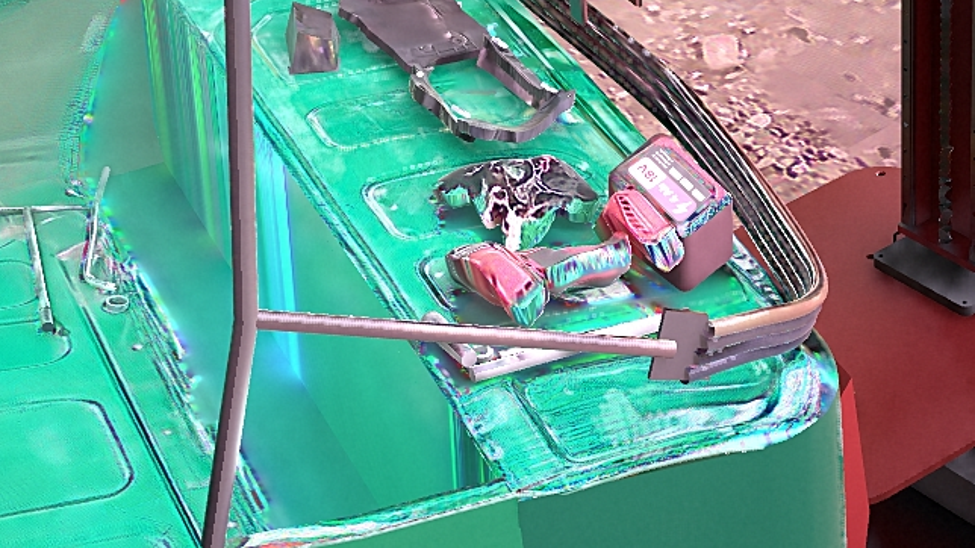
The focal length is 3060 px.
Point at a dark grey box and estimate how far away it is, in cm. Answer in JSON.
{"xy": [309, 43], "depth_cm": 335.8}
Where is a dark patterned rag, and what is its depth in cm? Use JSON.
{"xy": [533, 189], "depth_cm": 304.5}
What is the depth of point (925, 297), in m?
3.89
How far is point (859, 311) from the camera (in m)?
3.88
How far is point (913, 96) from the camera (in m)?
3.84
